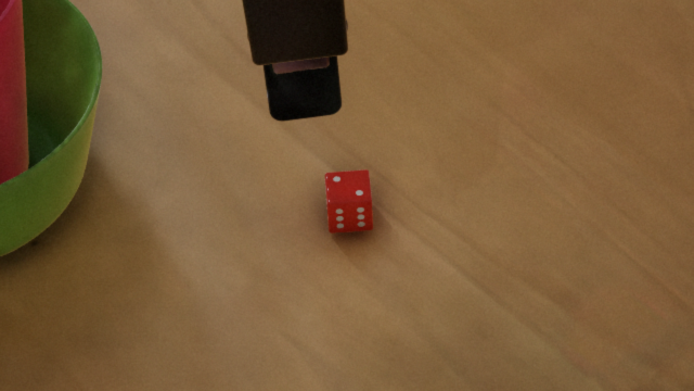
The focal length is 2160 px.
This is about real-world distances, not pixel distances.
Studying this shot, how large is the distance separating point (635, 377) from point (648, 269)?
4.6 centimetres

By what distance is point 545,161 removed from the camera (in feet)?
2.494

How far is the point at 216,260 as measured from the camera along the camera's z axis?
73.4cm

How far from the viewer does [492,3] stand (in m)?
0.818

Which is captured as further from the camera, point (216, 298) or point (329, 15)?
point (216, 298)

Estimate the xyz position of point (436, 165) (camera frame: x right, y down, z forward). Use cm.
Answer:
(3.2, -1.0, 76.1)

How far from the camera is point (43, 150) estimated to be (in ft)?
2.527

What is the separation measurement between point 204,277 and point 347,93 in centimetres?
9.9

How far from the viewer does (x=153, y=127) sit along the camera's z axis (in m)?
0.779

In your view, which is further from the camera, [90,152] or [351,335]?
[90,152]

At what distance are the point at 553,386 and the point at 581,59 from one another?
0.153m

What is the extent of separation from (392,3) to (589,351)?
182 millimetres

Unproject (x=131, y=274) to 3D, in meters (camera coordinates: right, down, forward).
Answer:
(-0.073, 0.027, 0.732)

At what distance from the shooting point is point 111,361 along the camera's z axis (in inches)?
27.79

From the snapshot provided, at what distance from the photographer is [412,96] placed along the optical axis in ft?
2.576

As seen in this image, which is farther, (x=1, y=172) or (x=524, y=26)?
(x=524, y=26)

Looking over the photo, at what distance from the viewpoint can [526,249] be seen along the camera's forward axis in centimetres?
73.2

